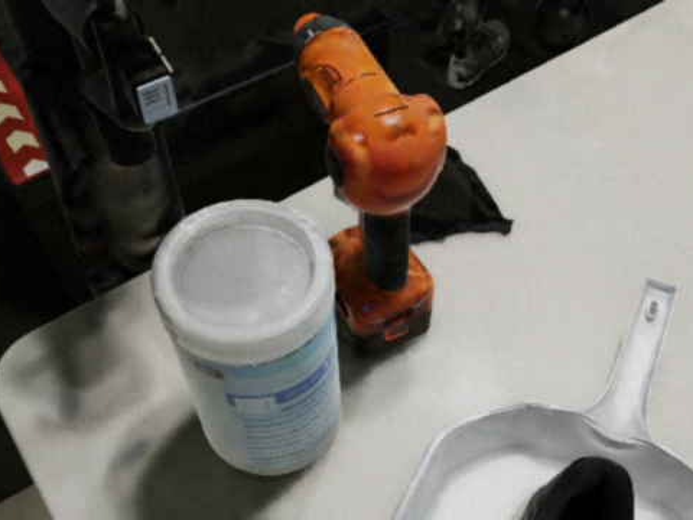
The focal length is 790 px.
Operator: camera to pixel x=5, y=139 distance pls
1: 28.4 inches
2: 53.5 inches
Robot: 2
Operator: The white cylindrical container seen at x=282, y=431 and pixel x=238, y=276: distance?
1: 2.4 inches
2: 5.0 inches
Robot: 2
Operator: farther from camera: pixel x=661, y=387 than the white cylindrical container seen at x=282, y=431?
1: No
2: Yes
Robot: 2
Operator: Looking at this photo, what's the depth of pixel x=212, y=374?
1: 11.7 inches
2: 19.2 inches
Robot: 2
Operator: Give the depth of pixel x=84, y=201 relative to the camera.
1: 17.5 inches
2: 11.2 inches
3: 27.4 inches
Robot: 3
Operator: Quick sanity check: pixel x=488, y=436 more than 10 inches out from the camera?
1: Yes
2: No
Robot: 1
